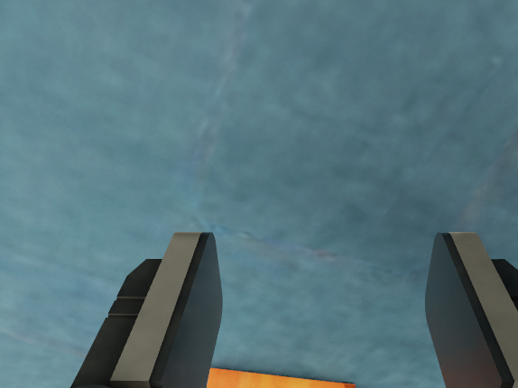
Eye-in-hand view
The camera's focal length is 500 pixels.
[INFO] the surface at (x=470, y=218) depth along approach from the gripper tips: 11.8 cm
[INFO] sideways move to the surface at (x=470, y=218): right: 7.0 cm
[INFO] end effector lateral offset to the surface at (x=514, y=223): right: 9.1 cm
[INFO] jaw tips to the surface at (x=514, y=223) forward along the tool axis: 11.8 cm
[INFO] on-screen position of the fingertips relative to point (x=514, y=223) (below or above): below
